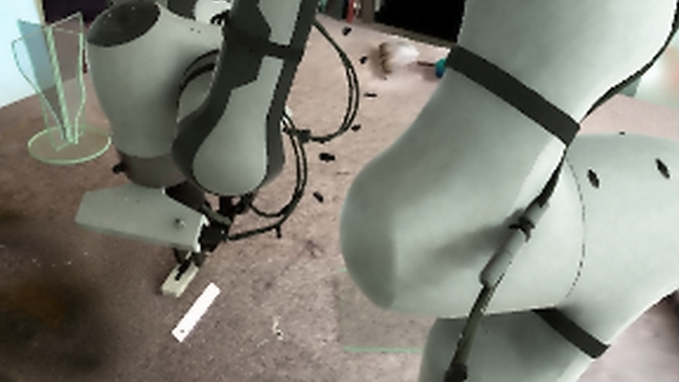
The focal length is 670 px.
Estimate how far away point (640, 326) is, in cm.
86.3
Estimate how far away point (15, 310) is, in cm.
81.5
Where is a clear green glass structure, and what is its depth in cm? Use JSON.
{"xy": [67, 137], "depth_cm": 112.3}
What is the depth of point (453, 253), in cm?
36.9
